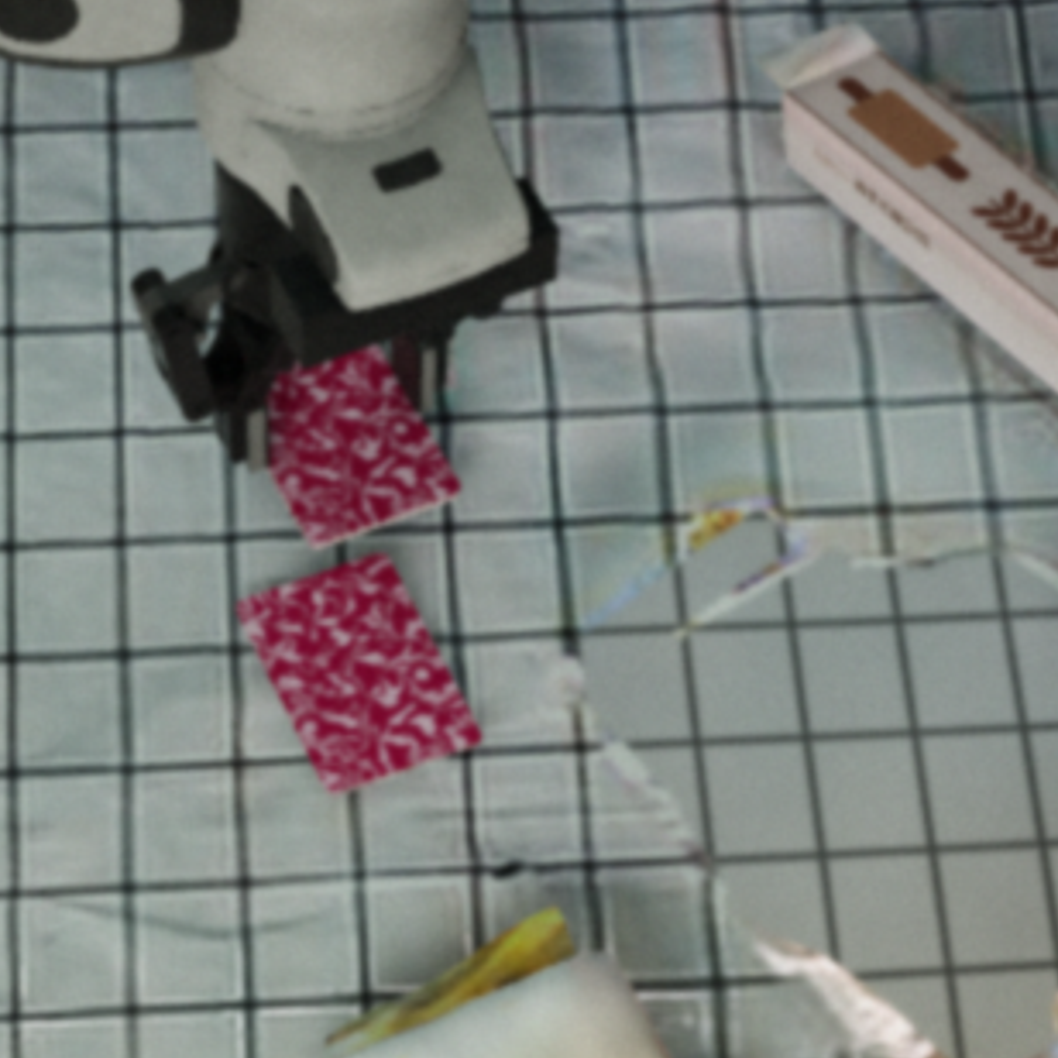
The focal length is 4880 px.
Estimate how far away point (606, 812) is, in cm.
166.0
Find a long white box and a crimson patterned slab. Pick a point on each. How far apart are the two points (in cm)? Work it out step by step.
Long white box: at (922, 197), depth ≈ 174.3 cm
Crimson patterned slab: at (321, 664), depth ≈ 168.5 cm
Difference in the image plane ≈ 26.9 cm
Depth difference = 174.3 − 168.5 = 5.8 cm
Total distance = √(difference in the image plane² + depth difference²) = √(26.9² + 5.8²) = 27.5 cm
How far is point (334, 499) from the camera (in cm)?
170.4
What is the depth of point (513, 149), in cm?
182.2
